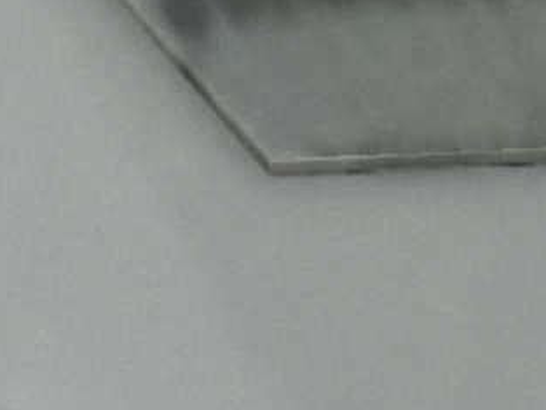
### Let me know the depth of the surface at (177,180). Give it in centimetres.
9.3 cm

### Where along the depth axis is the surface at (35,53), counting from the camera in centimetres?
10.0 cm

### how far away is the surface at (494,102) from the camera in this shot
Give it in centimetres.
9.3 cm

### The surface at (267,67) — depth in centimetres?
9.4 cm

